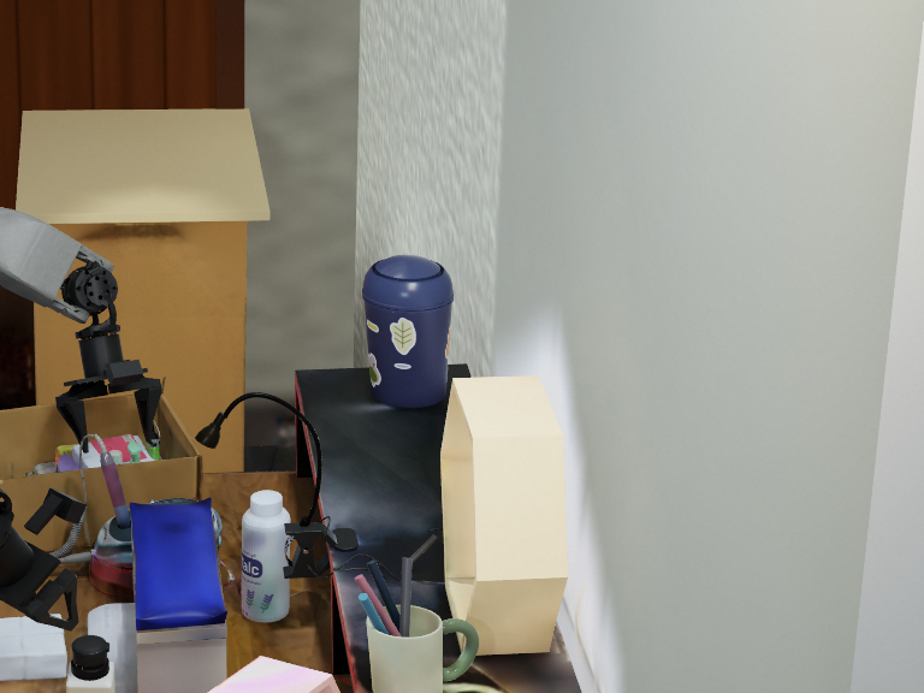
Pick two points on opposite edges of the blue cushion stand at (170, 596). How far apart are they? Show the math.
Actual size: about 10.5 cm
Endpoints: (133, 598), (222, 594)
Size in the image = sqrt((222 - 133)^2 + (598 - 594)^2) = 89 px
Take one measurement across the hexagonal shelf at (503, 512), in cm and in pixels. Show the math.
Actual size: about 31.3 cm
Endpoints: (499, 376), (509, 653)
Size in the image = sqrt((509 - 499)^2 + (653 - 376)^2) = 277 px
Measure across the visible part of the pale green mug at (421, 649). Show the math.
Actual size: about 12.1 cm
Endpoints: (369, 649), (478, 649)
Size in the image = 478 - 369 = 109 px
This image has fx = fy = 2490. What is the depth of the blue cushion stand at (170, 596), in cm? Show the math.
Depth = focal length * actual size / size in the image = 2490 * 10.5 / 89 = 293.8 cm
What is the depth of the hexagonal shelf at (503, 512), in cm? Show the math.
Depth = focal length * actual size / size in the image = 2490 * 31.3 / 277 = 281.4 cm
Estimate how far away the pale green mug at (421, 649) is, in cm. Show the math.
Depth = focal length * actual size / size in the image = 2490 * 12.1 / 109 = 276.4 cm
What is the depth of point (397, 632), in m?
2.70
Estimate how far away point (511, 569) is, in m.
2.70
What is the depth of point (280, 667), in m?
2.62
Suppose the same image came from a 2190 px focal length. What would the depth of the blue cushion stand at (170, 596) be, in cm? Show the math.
Depth = focal length * actual size / size in the image = 2190 * 10.5 / 89 = 258.4 cm
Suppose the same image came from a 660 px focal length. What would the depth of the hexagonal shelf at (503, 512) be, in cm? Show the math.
Depth = focal length * actual size / size in the image = 660 * 31.3 / 277 = 74.6 cm
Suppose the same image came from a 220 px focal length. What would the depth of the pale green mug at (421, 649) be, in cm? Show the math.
Depth = focal length * actual size / size in the image = 220 * 12.1 / 109 = 24.4 cm
